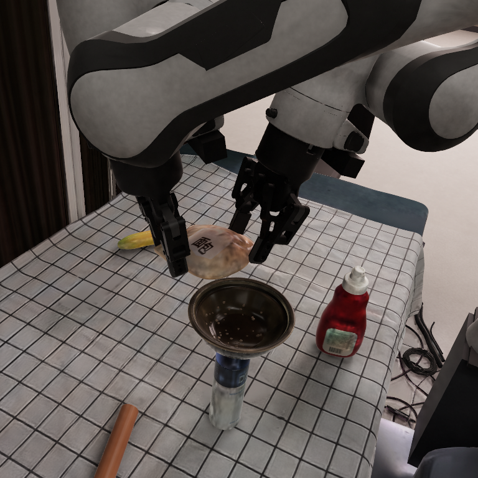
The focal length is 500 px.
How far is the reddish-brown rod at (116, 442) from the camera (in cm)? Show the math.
Actual size ≈ 2.5 cm
Opposite edges: (108, 439), (126, 446)
Size in pixels = √((126 - 108)² + (446 - 439)²) = 19 px
Distance = focal length × actual size / size in pixels = 500 × 2.5 / 19 = 65.8 cm
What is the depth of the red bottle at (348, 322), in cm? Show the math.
Actual size ≈ 7.4 cm
Opposite edges: (321, 315), (365, 327)
Size in pixels = √((365 - 321)² + (327 - 315)²) = 46 px
Distance = focal length × actual size / size in pixels = 500 × 7.4 / 46 = 80.4 cm
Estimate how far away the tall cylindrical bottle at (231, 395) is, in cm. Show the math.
Actual size ≈ 4.5 cm
Opposite edges: (211, 392), (243, 397)
Size in pixels = √((243 - 211)² + (397 - 392)²) = 32 px
Distance = focal length × actual size / size in pixels = 500 × 4.5 / 32 = 70.3 cm
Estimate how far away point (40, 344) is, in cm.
81.9
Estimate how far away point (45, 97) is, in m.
1.015
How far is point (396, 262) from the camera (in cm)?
111.0
